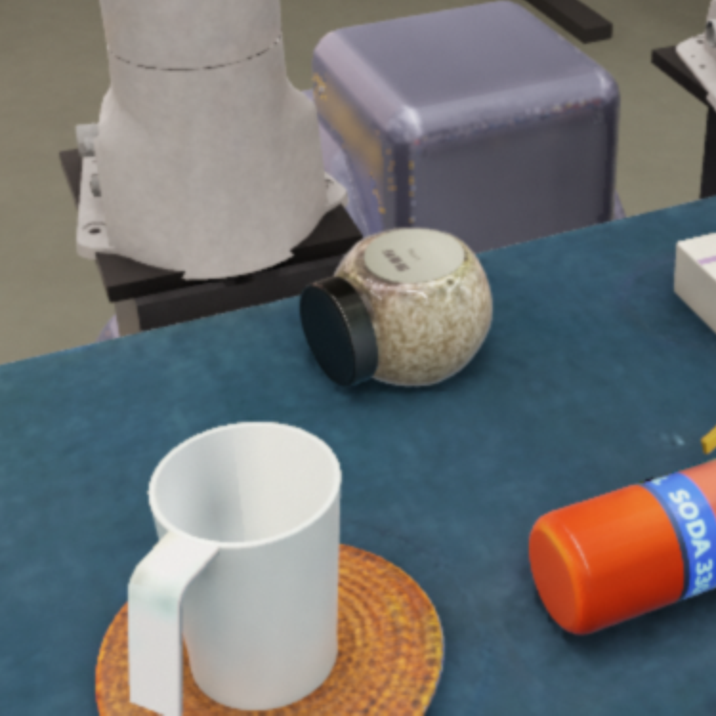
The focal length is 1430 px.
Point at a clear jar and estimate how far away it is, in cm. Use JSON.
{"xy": [445, 281], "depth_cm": 80.2}
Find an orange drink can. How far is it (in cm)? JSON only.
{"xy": [625, 569], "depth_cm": 63.8}
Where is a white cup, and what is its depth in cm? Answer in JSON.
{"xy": [260, 625], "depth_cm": 58.9}
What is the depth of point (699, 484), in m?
0.669
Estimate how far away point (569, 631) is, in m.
0.653
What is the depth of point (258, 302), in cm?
94.1
